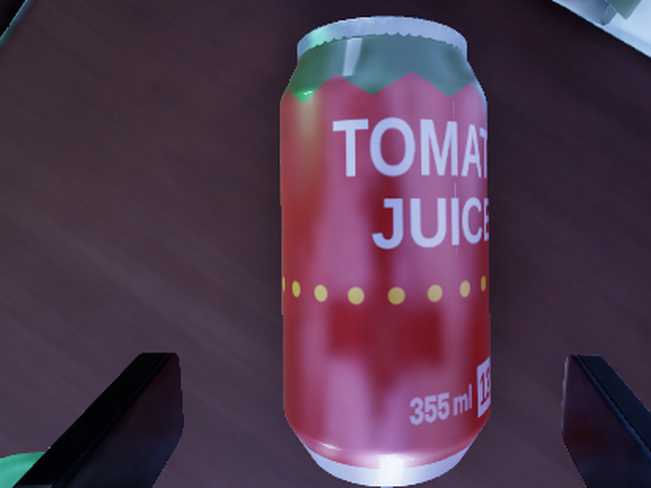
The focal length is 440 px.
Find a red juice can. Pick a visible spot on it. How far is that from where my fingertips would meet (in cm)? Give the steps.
Where the fingertips would meet: pixel (370, 360), depth ≈ 11.2 cm
Red juice can: pixel (378, 301), depth ≈ 11.2 cm
Ahead = object depth − fingertip depth = 11.2 − 11.2 = 0.0 cm
Right of the fingertips ≈ 0.2 cm
Down from the fingertips ≈ -1.5 cm
Distance = √(ahead² + right² + down²) = √(0.0² + 0.2² + (-1.5)²) = 1.5 cm
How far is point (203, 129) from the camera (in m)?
0.179
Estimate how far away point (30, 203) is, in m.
0.180
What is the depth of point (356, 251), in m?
0.113
